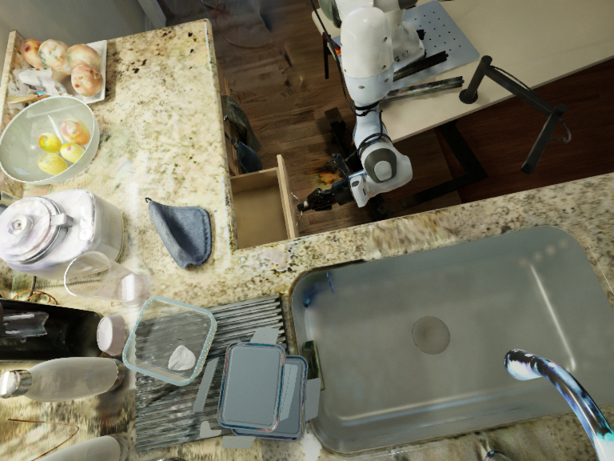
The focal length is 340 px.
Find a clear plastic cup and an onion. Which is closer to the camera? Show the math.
Clear plastic cup: at (113, 276), depth ~ 74.6 cm
Onion: at (89, 75), depth ~ 106.8 cm
Compare the depths: 74.6 < 106.8
Closer: clear plastic cup
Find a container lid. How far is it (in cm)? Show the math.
Location: (259, 377)
Opposite edges: (223, 374), (294, 384)
Span in pixels = sqrt((294 - 223)**2 + (384 - 374)**2) = 72 px
Real span ~ 16.8 cm
Depth = focal length * real span / span in pixels = 340 * 16.8 / 72 = 79.3 cm
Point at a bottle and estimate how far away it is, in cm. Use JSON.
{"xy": [43, 377], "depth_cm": 61.5}
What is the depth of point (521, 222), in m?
0.863
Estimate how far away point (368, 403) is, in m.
0.967
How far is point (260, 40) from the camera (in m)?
2.403
